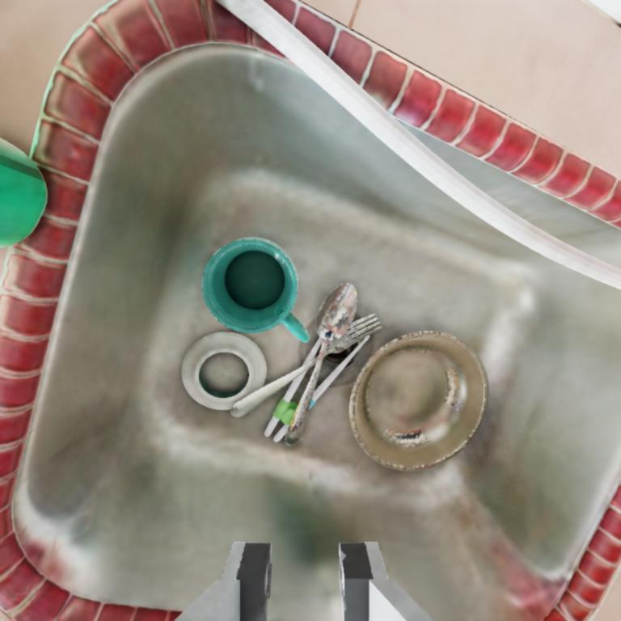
[request] Is it the metal utensil near (266, 391) or the spot at pixel (513, 80) that's farther from the camera?
[reply] The metal utensil near (266, 391)
[request] Quick one: depth of the white training chopsticks near (280, 412) (centimetres)? Round it. Write numbers in words.
[reply] Thirty-two centimetres
[request] The round dish near (444, 378) — depth (centimetres)? Round it. Write numbers in words.
[reply] Thirty-five centimetres
[request] Of the two, the spot at pixel (52, 37) and the spot at pixel (544, 593), which one is farther back?
[reply] The spot at pixel (544, 593)
[request] Could you estimate how far the spot at pixel (344, 317) is from the camera (centimetres)? Round it. Write numbers in words.
[reply] Thirty-one centimetres
